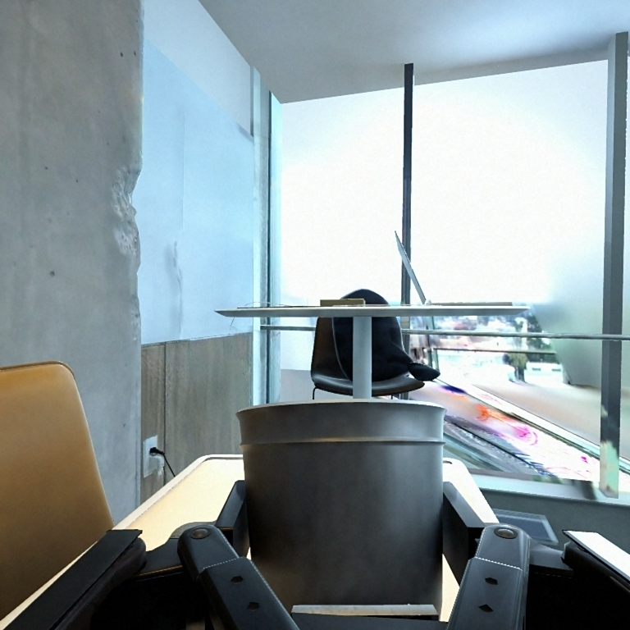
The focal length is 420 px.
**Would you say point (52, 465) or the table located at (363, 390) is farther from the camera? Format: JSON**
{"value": "table located at (363, 390)"}

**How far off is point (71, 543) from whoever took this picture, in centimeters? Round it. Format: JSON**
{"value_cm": 39}

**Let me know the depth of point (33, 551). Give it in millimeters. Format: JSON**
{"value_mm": 350}

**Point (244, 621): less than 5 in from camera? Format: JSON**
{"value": true}

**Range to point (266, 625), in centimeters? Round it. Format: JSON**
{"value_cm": 7}

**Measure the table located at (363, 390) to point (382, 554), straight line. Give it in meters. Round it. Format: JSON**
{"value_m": 1.19}

